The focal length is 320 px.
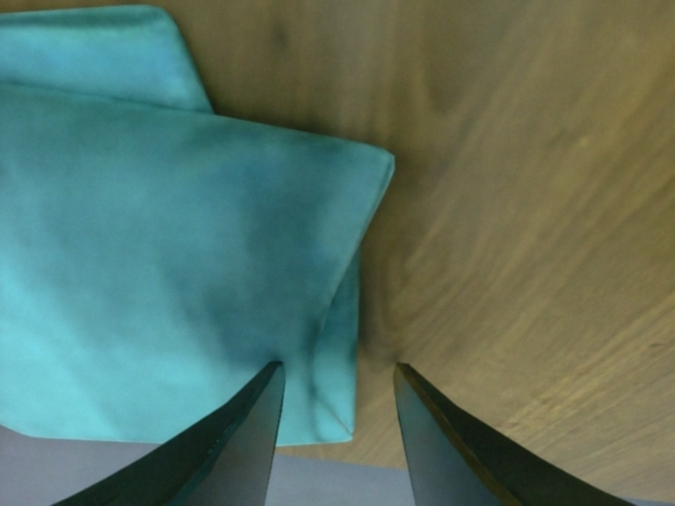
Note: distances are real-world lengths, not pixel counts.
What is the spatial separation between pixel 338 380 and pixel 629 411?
138 millimetres

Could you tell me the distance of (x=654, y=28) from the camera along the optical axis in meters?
0.06

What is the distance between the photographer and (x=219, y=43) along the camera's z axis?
61 millimetres

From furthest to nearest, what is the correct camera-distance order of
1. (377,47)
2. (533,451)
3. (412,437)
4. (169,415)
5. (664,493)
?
(664,493) → (533,451) → (169,415) → (412,437) → (377,47)

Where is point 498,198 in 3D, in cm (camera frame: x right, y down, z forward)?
(4.0, -1.4, 7.9)

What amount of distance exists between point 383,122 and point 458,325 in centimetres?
7.7

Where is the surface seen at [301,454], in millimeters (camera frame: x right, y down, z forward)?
(-23, 130, 204)

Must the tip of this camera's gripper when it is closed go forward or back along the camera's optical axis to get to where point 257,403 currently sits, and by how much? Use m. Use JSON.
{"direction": "back", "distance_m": 0.033}

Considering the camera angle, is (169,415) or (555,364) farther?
(169,415)

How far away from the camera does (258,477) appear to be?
3.41 inches

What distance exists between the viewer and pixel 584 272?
0.09 m

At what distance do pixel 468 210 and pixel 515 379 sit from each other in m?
0.09

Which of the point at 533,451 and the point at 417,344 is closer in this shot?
the point at 417,344

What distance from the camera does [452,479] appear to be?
64 millimetres

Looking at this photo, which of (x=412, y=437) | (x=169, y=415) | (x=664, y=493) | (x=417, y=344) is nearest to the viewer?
(x=412, y=437)

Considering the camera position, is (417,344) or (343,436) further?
(343,436)

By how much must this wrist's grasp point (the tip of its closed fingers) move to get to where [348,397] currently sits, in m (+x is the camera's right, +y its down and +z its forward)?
(0.004, 0.026, 0.024)

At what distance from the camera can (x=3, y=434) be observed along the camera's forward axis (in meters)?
0.23

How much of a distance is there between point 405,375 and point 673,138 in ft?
0.29

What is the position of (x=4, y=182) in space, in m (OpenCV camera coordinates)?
(-0.077, -0.016, 0.073)

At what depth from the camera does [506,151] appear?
7.2 centimetres

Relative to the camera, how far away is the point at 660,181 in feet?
0.24

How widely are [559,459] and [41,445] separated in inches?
13.60

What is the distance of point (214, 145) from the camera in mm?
66

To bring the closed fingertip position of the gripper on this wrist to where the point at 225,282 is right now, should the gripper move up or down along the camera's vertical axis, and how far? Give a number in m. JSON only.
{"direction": "up", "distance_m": 0.029}

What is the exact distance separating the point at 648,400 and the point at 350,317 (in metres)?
0.14

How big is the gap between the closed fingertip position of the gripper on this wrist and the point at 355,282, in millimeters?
36
